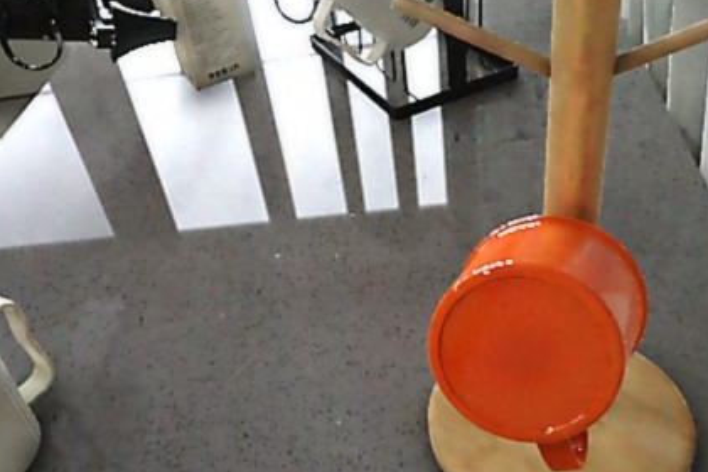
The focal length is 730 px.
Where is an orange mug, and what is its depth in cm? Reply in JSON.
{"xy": [555, 304], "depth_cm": 23.6}
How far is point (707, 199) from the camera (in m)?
0.504
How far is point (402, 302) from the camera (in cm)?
48.6
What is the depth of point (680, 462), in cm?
34.6
